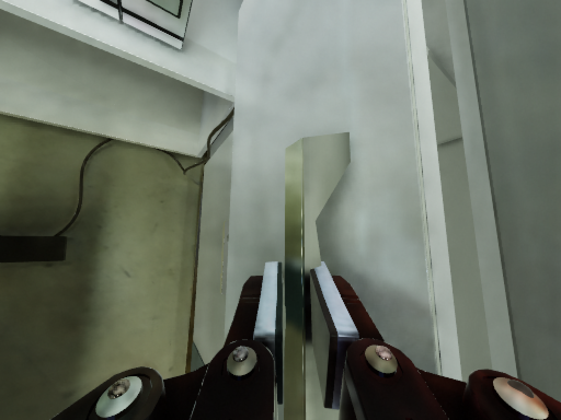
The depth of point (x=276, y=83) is 15.7cm.
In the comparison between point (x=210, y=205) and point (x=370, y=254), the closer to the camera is point (x=370, y=254).
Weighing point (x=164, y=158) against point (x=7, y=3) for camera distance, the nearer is point (x=7, y=3).
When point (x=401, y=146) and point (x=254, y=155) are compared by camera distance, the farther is point (x=254, y=155).
